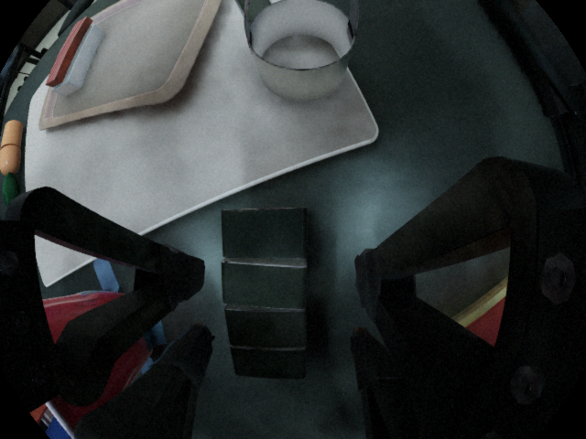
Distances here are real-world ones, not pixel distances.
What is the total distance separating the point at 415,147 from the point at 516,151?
11.3cm

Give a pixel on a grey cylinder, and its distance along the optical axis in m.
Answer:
(305,16), 0.096 m

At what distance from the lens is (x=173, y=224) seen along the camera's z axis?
0.13 m

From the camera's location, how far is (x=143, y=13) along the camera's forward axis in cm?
11.3

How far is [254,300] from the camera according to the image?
3.60 inches

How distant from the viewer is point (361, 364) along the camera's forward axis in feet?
0.26

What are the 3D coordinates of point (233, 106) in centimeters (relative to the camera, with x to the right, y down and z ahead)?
(-3.5, -6.7, 11.9)

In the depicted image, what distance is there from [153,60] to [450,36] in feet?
0.80

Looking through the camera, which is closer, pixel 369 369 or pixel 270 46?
pixel 369 369

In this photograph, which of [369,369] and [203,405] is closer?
[369,369]

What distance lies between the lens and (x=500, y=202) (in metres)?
0.02

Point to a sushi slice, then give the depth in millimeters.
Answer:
(276,326), 91 millimeters

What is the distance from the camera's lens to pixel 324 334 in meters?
0.13

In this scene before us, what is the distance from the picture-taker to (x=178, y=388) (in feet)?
0.20

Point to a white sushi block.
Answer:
[75,85]

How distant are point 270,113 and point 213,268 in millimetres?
98

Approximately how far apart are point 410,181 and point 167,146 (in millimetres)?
153

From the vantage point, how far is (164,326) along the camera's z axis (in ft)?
0.44

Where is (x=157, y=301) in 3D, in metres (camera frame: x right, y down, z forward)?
(-0.045, 0.027, 0.062)

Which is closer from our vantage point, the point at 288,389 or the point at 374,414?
the point at 374,414
